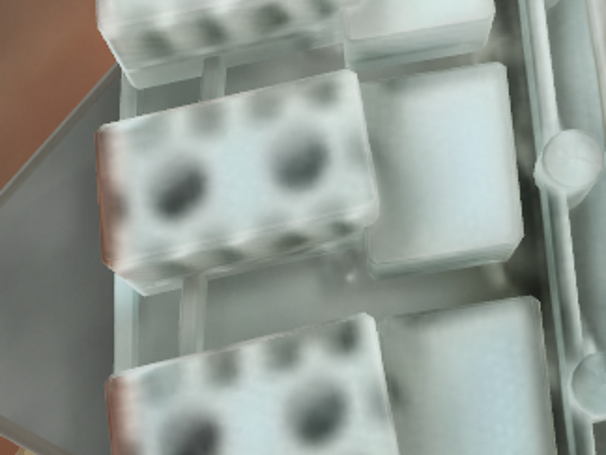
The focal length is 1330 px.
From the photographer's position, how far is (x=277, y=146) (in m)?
0.108

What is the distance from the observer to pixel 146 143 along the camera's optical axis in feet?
0.357

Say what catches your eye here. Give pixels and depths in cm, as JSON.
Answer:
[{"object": "off-white electrical module", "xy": [307, 246], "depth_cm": 11.7}]

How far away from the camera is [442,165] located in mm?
114

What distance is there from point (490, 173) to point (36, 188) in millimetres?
51

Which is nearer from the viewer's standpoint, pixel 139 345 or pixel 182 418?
pixel 182 418

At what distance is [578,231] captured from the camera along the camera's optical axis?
12.6 cm

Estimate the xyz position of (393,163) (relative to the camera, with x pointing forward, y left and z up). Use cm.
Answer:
(11.5, -0.8, 0.5)

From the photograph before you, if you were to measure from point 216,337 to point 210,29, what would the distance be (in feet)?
0.091

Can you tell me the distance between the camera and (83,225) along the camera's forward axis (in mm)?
140

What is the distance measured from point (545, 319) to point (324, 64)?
3.2 cm

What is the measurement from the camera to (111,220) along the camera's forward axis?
0.354 ft

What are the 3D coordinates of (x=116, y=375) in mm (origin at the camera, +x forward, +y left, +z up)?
(106, 15, -12)

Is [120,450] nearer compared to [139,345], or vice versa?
[120,450]

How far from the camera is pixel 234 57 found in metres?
0.124

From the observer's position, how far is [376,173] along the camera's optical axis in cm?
11.4
